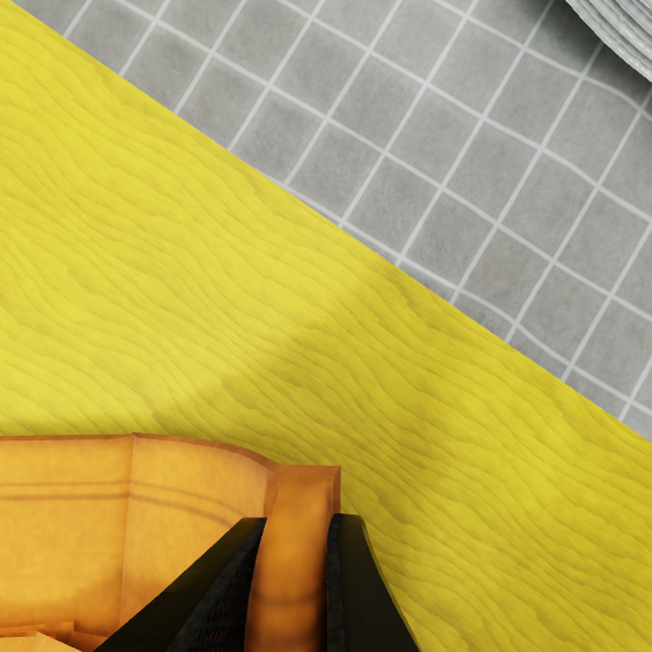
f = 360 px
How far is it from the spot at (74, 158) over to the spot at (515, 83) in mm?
I'd say 227 millimeters.

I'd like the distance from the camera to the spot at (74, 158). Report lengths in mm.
Somewhere near 133 millimeters.

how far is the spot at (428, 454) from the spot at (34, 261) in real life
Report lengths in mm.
Just about 147 millimeters.

